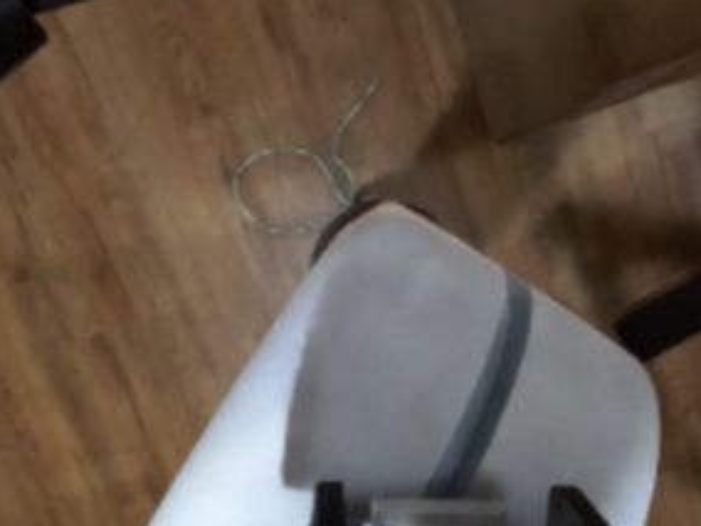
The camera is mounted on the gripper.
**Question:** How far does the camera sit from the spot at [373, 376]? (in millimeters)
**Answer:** Around 181 millimeters.

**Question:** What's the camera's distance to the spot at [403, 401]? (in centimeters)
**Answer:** Around 17.9 centimeters.

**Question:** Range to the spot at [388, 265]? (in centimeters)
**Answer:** Around 20.5 centimeters.

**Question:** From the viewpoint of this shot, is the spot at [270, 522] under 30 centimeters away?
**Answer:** Yes.

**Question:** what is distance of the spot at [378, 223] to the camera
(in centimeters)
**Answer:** Around 22.7 centimeters.

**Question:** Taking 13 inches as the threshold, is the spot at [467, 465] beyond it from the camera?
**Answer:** No.

